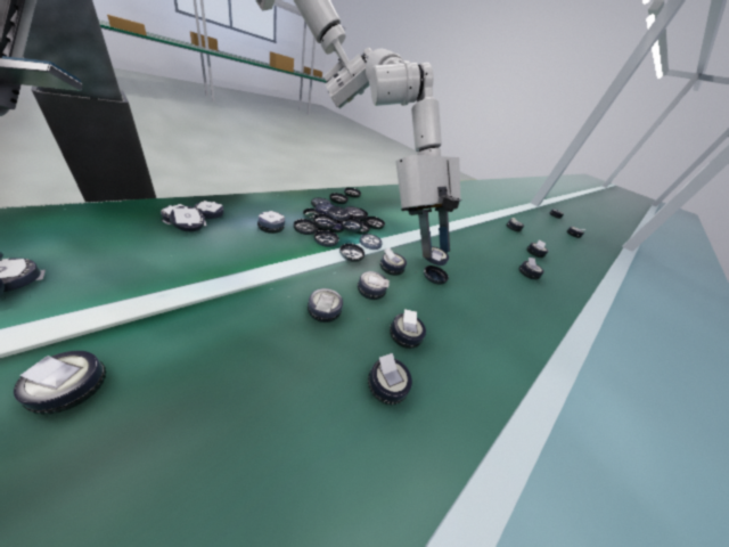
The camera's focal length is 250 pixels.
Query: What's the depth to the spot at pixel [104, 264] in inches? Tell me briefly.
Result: Roughly 14.5 in from the viewpoint.
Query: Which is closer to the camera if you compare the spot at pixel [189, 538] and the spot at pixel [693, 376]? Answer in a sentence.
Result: The spot at pixel [189, 538] is closest.
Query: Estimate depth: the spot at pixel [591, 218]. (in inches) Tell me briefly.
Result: About 52.8 in.
